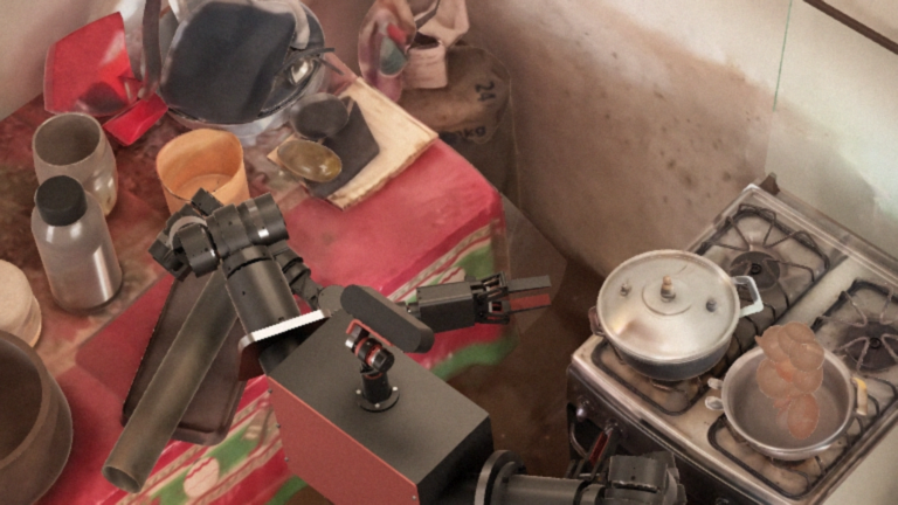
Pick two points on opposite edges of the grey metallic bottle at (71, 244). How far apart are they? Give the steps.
Physical size ≈ 13.5 cm
Edges: (39, 255), (109, 232)
Apparent size = √((109 - 39)² + (255 - 232)²) = 74 px
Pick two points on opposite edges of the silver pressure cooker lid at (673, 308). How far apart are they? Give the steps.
Physical size ≈ 25.0 cm
Edges: (596, 308), (740, 308)
Apparent size = 740 - 596 = 144 px
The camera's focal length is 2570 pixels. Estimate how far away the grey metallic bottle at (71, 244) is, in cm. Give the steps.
Distance from the camera = focal length · physical size / apparent size = 2570 · 13.5 / 74 = 468.9 cm
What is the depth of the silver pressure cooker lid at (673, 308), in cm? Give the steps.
Distance from the camera = focal length · physical size / apparent size = 2570 · 25.0 / 144 = 446.2 cm
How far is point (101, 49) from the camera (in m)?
5.022
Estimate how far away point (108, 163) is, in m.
4.883
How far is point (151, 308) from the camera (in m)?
4.844
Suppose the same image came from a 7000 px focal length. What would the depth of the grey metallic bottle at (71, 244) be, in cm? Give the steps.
Distance from the camera = focal length · physical size / apparent size = 7000 · 13.5 / 74 = 1277.0 cm
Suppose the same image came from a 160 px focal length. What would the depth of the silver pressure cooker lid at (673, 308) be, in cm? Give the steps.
Distance from the camera = focal length · physical size / apparent size = 160 · 25.0 / 144 = 27.8 cm
